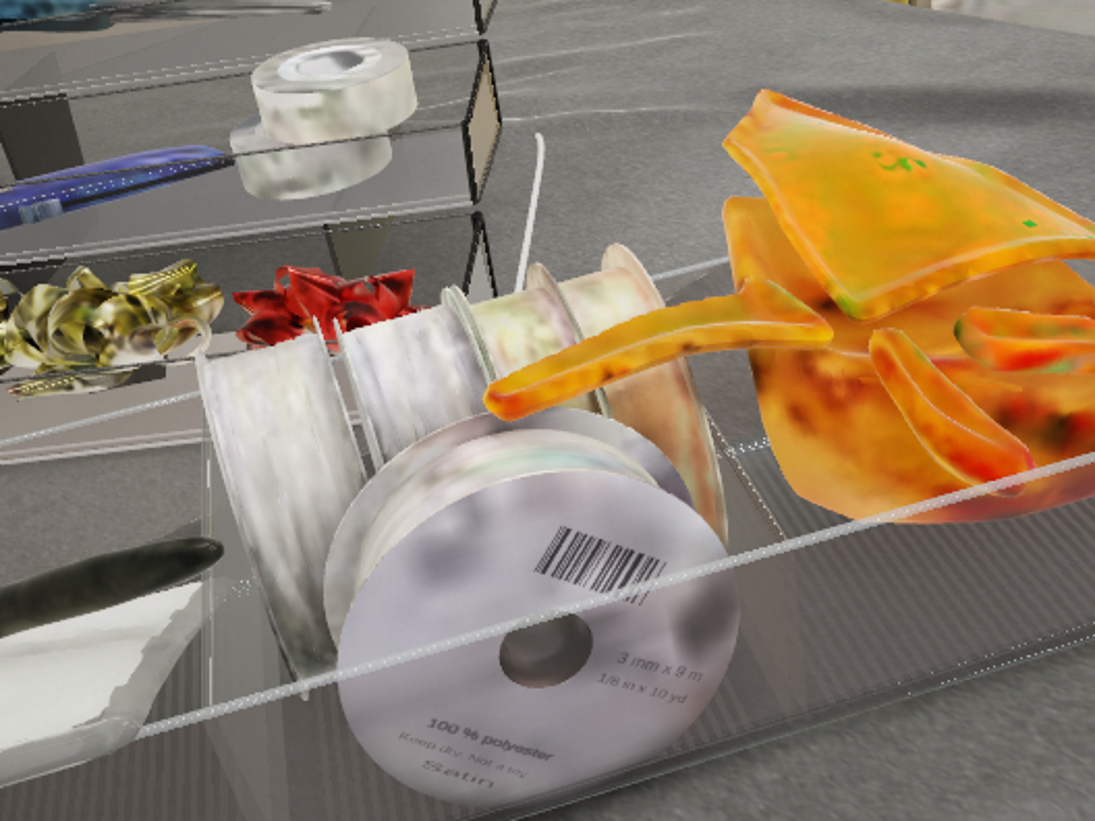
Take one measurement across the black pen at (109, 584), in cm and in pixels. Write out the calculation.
True span ≈ 1.1 cm
Edges: (101, 553), (115, 605)
Span in the image = √((115 − 101)² + (605 − 553)²) = 54 px
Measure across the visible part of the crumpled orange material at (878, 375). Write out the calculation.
True span ≈ 9.0 cm
Edges: (839, 513), (941, 153)
Span in the image = √((941 − 839)² + (513 − 153)²) = 374 px
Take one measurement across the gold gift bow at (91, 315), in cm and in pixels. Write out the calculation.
True span ≈ 6.9 cm
Edges: (6, 326), (223, 300)
Span in the image = √((223 − 6)² + (326 − 300)²) = 219 px
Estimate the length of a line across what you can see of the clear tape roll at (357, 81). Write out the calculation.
True span ≈ 5.4 cm
Edges: (257, 103), (412, 77)
Span in the image = √((412 − 257)² + (103 − 77)²) = 157 px
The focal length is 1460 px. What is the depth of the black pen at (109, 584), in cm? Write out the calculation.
Depth = focal length × true span ÷ span in the image = 1460 × 1.1 ÷ 54 = 29.7 cm
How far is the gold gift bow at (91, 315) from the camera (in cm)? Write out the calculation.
Depth = focal length × true span ÷ span in the image = 1460 × 6.9 ÷ 219 = 46.0 cm
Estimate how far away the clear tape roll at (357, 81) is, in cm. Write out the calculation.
Depth = focal length × true span ÷ span in the image = 1460 × 5.4 ÷ 157 = 50.2 cm
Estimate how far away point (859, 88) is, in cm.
64.5
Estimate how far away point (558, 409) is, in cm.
29.3
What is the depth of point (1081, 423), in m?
0.325
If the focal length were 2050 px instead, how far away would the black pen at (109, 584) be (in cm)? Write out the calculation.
Depth = focal length × true span ÷ span in the image = 2050 × 1.1 ÷ 54 = 41.8 cm
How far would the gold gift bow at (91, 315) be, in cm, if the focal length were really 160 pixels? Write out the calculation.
Depth = focal length × true span ÷ span in the image = 160 × 6.9 ÷ 219 = 5.0 cm
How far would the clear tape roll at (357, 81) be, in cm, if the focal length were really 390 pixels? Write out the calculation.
Depth = focal length × true span ÷ span in the image = 390 × 5.4 ÷ 157 = 13.4 cm
